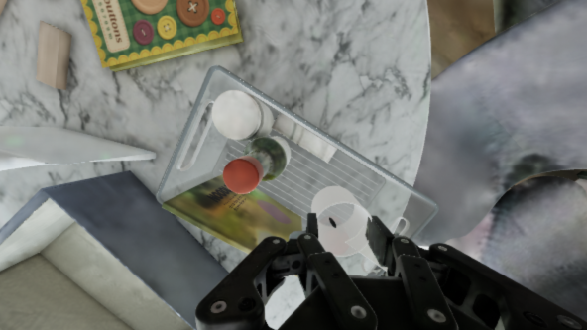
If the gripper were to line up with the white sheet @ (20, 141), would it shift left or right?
Left

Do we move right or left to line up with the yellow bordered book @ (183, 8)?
Left

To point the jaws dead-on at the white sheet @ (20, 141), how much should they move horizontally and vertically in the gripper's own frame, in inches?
13.3 inches left, then 2.5 inches up

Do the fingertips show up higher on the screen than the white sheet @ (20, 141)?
No

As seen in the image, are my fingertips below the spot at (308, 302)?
No

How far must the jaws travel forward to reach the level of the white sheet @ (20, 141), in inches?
Roughly 2.6 inches

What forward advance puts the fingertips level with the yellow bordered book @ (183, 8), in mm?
Roughly 153 millimetres

